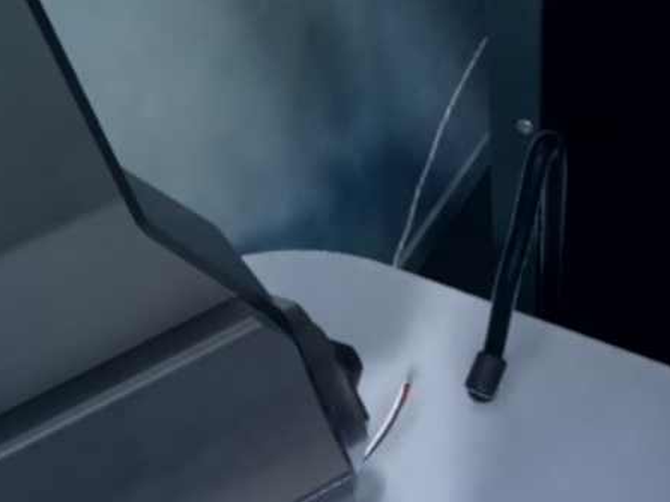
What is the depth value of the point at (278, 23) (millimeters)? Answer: The camera is separated from the point at (278, 23) by 512 millimetres.
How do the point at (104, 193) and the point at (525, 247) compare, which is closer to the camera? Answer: From the camera's viewpoint, the closer of the point at (104, 193) and the point at (525, 247) is the point at (104, 193).
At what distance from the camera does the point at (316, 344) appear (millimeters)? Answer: The point at (316, 344) has a depth from the camera of 187 millimetres.
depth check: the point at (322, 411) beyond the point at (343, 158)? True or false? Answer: false
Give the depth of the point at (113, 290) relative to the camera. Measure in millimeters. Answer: The photo places the point at (113, 290) at a depth of 154 millimetres.
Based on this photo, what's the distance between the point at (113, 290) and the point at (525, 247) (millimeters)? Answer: The Euclidean distance from the point at (113, 290) to the point at (525, 247) measures 185 millimetres.
